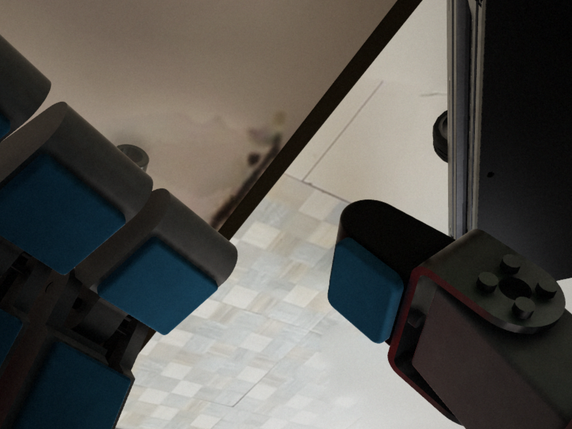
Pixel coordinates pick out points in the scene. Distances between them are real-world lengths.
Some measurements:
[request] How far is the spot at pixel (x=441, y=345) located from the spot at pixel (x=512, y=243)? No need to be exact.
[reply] 83 cm
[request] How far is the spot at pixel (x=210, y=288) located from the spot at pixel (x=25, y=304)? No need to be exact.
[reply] 4 cm
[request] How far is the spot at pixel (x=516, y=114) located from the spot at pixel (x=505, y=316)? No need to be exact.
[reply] 69 cm
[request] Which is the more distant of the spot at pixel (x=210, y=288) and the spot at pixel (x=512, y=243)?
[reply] the spot at pixel (x=512, y=243)
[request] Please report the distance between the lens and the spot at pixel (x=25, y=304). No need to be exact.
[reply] 13 cm
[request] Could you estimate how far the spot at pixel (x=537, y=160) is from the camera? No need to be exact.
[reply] 80 cm
